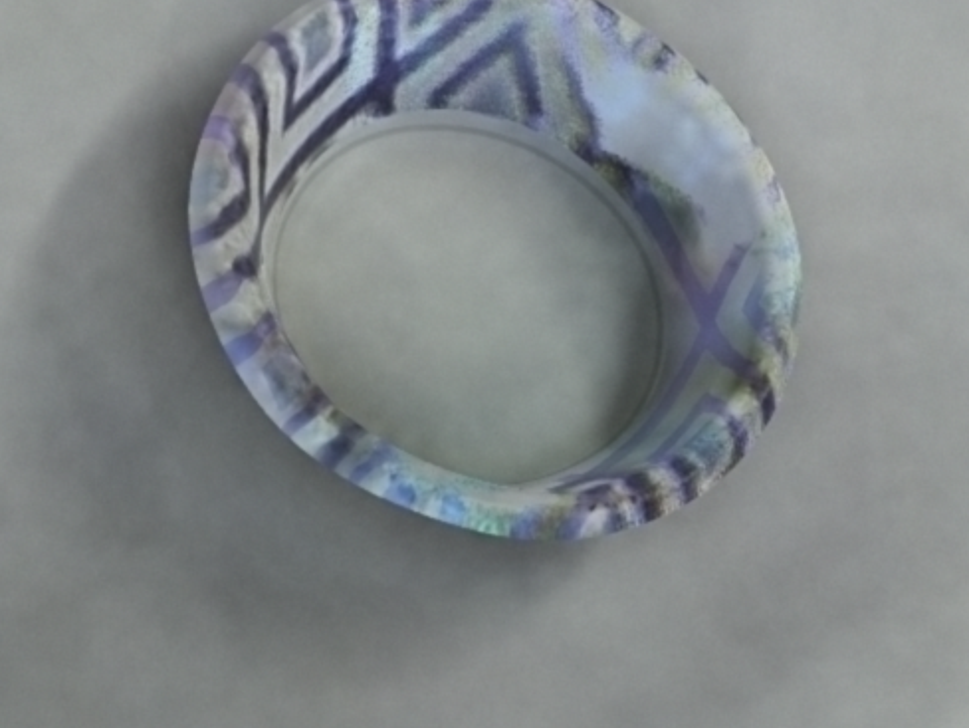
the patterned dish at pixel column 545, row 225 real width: 14.9 centimeters
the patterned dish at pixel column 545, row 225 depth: 63.2 centimeters
